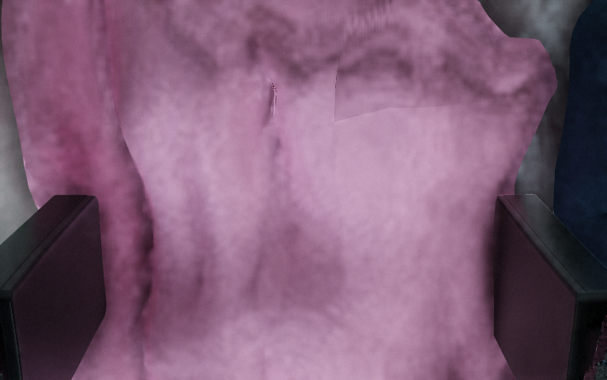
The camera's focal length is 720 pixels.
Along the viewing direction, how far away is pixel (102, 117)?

12.0 centimeters

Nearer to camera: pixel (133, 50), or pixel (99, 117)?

pixel (133, 50)

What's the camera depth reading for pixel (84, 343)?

10.9 centimeters

